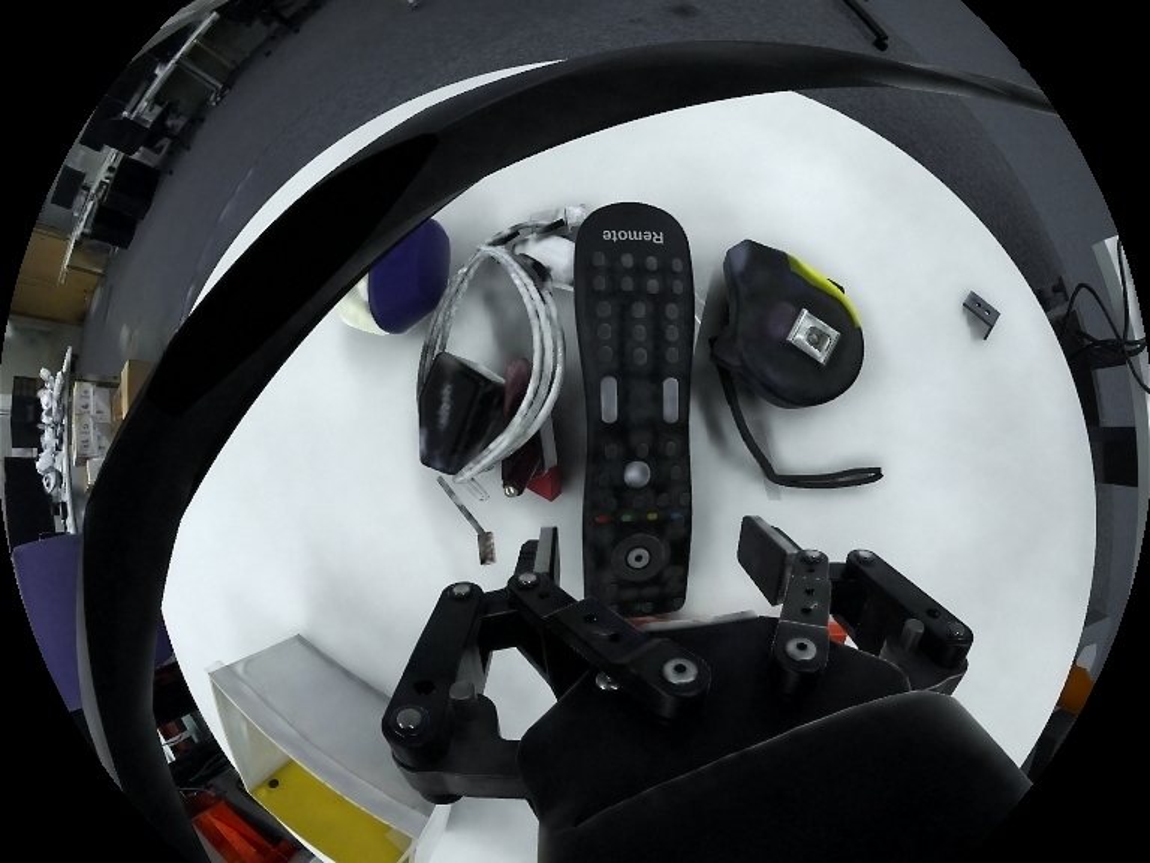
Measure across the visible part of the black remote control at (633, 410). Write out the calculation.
True span ≈ 4.4 cm
Endpoints: (585, 410), (690, 410)
Apparent span = 690 − 585 = 105 px
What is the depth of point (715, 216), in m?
0.199
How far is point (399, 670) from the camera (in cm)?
23.7
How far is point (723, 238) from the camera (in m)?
0.198
